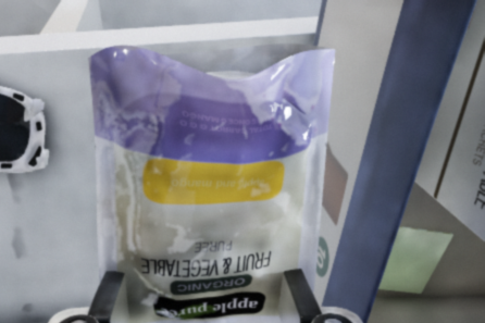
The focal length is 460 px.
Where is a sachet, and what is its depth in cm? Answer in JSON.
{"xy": [182, 141], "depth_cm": 13.0}
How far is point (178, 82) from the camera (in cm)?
12.2
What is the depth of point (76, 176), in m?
0.27
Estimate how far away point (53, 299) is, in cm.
31.5
